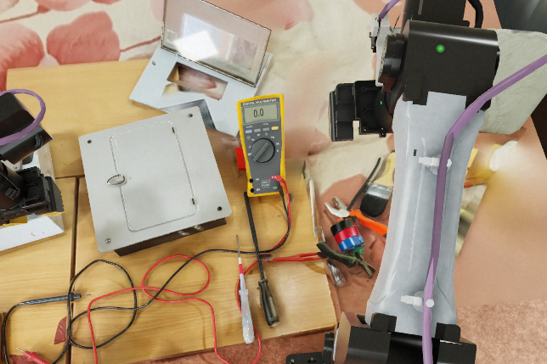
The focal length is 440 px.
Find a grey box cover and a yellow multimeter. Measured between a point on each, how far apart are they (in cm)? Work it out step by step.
Grey box cover: pixel (184, 178), depth ≈ 84.7 cm
Yellow multimeter: pixel (265, 151), depth ≈ 85.6 cm
Offset in the image plane ≈ 16.2 cm
Depth offset = 85.6 - 84.7 = 0.9 cm
Total distance = √(offset in the image plane² + depth offset²) = √(16.2² + 0.9²) = 16.2 cm
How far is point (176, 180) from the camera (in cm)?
84.5
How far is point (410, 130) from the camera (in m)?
0.330
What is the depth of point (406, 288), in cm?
32.1
